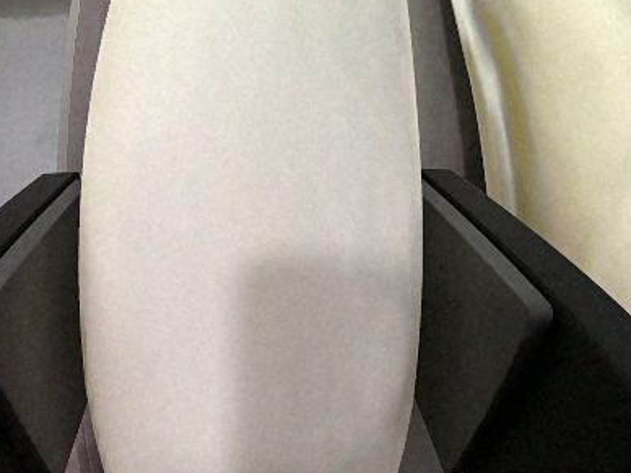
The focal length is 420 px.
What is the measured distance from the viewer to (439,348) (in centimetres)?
5.2

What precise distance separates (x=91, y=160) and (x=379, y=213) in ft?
0.102

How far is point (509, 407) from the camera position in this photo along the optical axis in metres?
0.040

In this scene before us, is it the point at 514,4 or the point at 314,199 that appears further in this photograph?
the point at 514,4

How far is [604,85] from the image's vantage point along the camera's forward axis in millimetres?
56

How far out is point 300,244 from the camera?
0.110 feet

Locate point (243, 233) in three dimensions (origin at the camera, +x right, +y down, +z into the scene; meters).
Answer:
(-0.006, 0.000, 0.033)

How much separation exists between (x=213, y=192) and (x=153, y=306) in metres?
0.011

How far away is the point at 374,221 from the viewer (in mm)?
37

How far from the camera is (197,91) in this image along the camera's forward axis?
33 mm

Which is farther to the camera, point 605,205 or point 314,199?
point 605,205

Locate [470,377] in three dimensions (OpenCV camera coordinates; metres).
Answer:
(0.018, 0.016, 0.044)

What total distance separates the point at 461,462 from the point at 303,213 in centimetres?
3.7

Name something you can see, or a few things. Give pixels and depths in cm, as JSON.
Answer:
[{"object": "white radish", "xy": [220, 34], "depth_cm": 3.4}]

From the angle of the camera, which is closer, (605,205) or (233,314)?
(233,314)

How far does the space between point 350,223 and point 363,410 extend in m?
0.017

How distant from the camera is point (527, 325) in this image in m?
0.035

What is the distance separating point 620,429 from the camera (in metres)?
0.025
